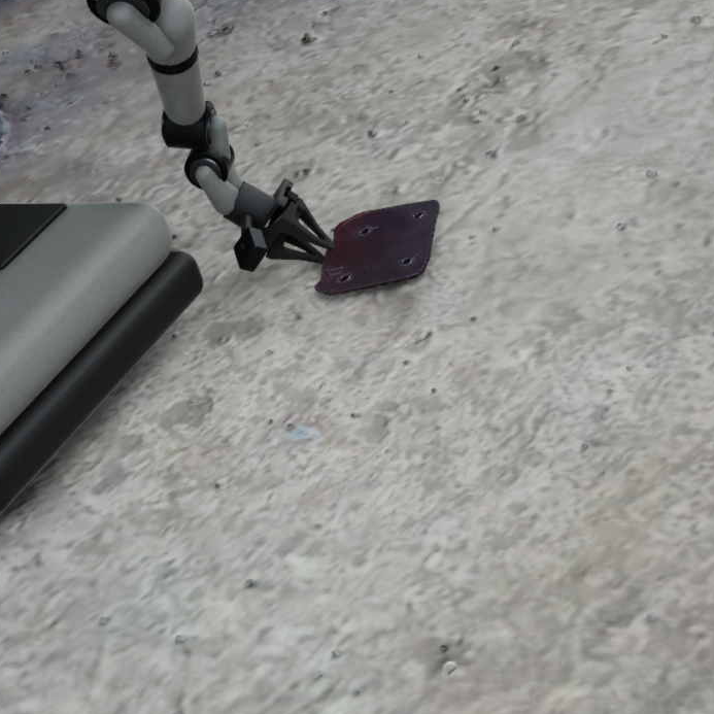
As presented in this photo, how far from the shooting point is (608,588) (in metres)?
2.144

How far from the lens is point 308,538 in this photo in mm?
2369

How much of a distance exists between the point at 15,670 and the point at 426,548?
460 millimetres

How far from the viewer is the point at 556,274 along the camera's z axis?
8.804 feet

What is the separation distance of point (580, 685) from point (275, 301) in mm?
945

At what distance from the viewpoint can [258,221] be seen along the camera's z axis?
2.834 meters

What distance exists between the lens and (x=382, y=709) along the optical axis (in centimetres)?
209.3

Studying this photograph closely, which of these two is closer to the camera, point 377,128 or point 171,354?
point 171,354

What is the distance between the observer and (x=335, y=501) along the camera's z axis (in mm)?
2413

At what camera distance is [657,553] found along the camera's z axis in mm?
2167

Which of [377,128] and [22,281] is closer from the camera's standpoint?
[22,281]

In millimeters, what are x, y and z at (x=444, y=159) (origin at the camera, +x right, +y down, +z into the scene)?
(123, -279, 3042)

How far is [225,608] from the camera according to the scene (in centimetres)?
230.7

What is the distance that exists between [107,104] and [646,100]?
39.32 inches

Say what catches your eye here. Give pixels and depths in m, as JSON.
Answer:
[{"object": "dark maroon metal plate", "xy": [401, 242], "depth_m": 2.853}]

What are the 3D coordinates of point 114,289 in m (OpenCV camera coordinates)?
(-0.297, -0.083, 2.654)

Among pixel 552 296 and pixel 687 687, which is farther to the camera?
pixel 552 296

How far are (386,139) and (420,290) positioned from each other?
463 millimetres
